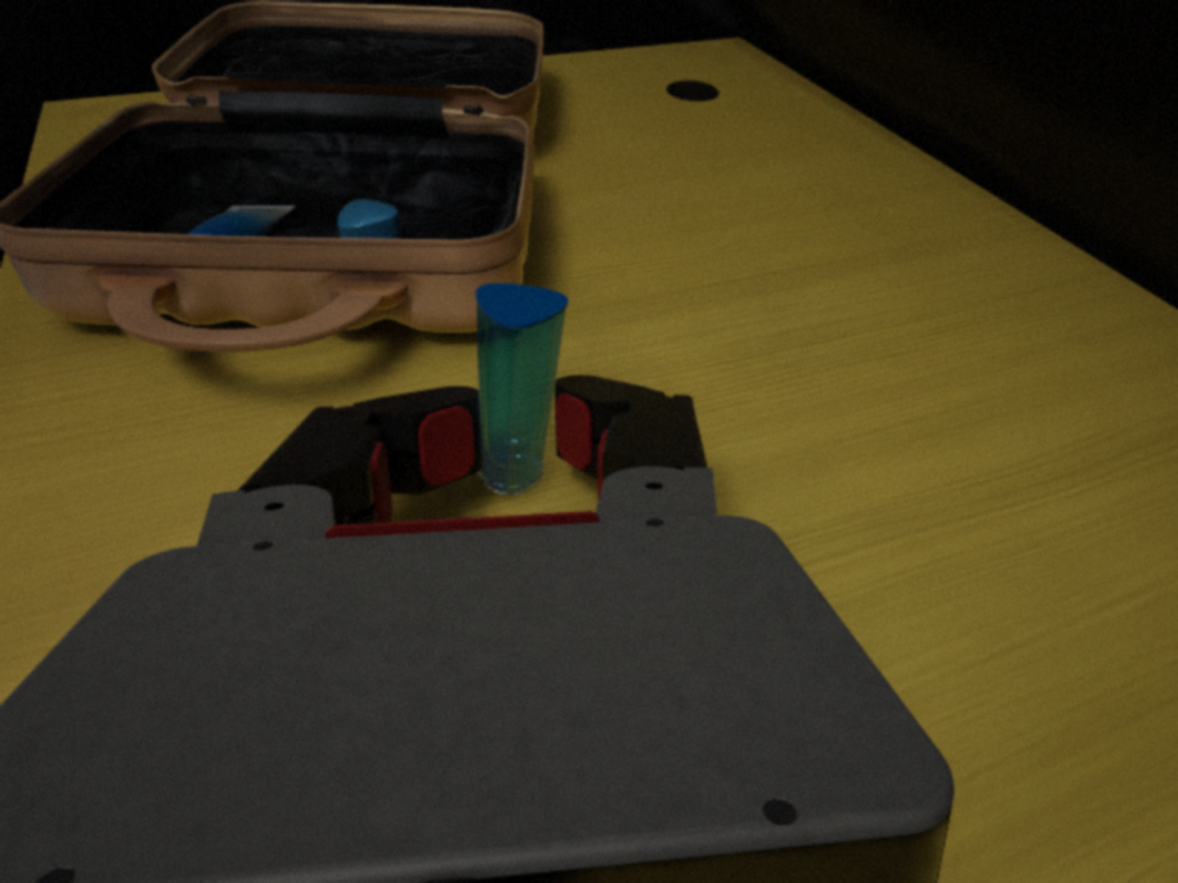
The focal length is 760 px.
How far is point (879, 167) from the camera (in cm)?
70.7
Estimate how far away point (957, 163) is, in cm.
73.5
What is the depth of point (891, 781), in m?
0.128
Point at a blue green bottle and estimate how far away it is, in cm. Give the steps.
Position in the image: (523, 342)
Opposite edges: (478, 389), (553, 389)
Span in pixels = 553 - 478 = 75 px
Real span ≈ 3.6 cm
Distance from the camera = focal length · real span / span in pixels = 760 · 3.6 / 75 = 36.5 cm
